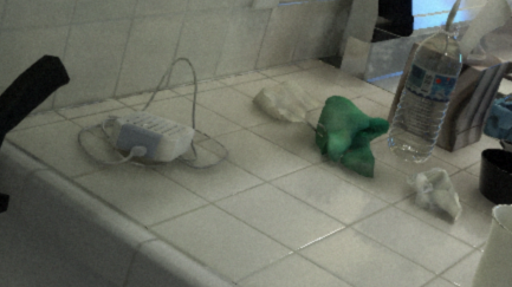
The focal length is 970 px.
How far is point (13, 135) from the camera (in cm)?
107.9
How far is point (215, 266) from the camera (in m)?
0.916
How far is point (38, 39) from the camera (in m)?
1.111
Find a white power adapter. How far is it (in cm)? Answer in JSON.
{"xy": [168, 136], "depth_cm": 109.0}
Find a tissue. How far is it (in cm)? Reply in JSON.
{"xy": [500, 8], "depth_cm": 136.9}
